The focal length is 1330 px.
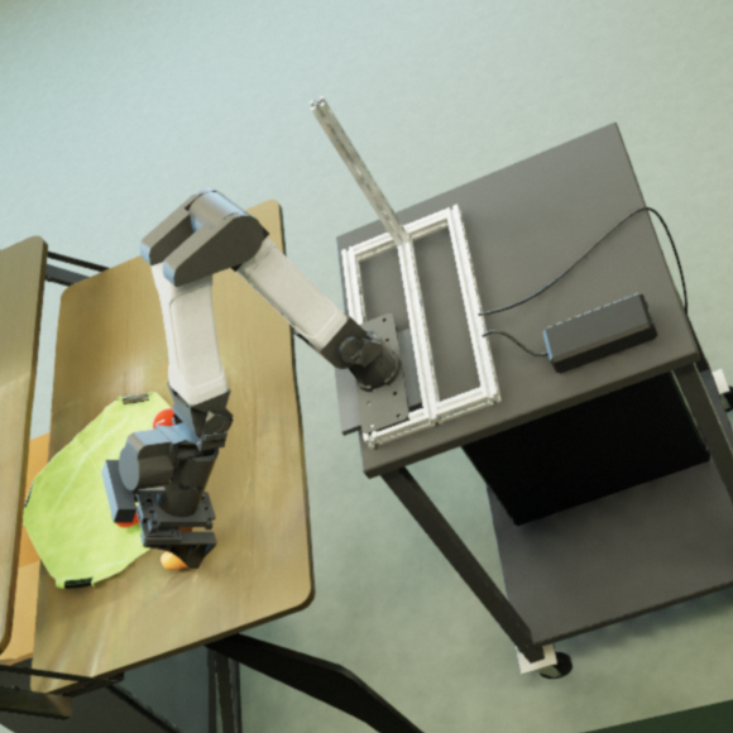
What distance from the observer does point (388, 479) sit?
6.026 feet

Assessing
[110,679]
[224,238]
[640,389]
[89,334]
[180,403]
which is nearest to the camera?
[224,238]

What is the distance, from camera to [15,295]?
7.229 feet

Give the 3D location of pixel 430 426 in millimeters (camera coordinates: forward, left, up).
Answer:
(1790, -86, -81)

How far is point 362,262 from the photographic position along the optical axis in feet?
6.721

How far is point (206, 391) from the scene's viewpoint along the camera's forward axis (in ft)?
5.434

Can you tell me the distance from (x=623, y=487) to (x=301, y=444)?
670mm

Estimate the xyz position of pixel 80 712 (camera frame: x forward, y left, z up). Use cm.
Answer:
(230.0, 49.4, -59.6)

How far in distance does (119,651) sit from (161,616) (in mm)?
74

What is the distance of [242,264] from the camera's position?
1.598 meters

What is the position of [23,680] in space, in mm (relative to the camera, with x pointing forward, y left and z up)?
(2203, 567, -519)

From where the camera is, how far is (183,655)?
8.280 ft

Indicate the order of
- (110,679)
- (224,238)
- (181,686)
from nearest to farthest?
(224,238) < (110,679) < (181,686)

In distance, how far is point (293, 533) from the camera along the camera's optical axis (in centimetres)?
181.5

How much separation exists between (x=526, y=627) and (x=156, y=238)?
1.000m

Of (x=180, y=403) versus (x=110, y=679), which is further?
(x=110, y=679)

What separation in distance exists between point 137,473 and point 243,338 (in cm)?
47.3

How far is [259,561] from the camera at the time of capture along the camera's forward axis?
1.812m

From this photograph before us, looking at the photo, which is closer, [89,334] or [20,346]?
[20,346]

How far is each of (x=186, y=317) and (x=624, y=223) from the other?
2.136ft

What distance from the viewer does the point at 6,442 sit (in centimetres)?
198.7

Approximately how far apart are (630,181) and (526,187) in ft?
0.533

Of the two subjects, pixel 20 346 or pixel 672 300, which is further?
pixel 20 346
